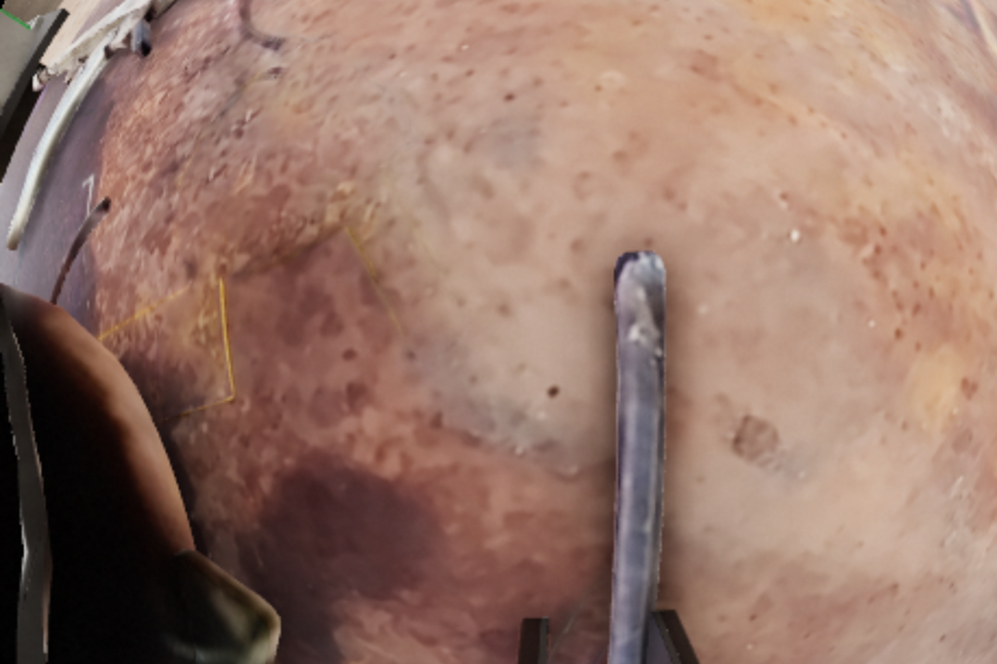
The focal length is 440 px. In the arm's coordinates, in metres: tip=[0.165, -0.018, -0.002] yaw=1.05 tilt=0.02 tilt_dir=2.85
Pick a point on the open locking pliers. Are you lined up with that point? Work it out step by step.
Open locking pliers: at (142, 51)
Going straight down, the gripper lands at: (595, 623)
Offset right in the picture ≈ -0.226 m
Offset up in the picture ≈ 0.230 m
Picture right, in the arm's axes = (cos(yaw), sin(yaw)) = (cos(1.05), sin(1.05)) = (0.498, 0.867)
Picture up, in the arm's axes = (-sin(yaw), cos(yaw)) = (-0.867, 0.498)
Move = offset right × picture right + offset up × picture up = -0.226 × (0.498, 0.867) + 0.230 × (-0.867, 0.498) = (-0.312, -0.081) m
New position = tip + move = (0.165, -0.018) + (-0.312, -0.081) = (-0.147, -0.099) m
Distance to move = √((-0.312)² + (-0.081)²) = 0.322 m
Lined up (within 0.02 m)? 0.322 ≥ 0.02, so no
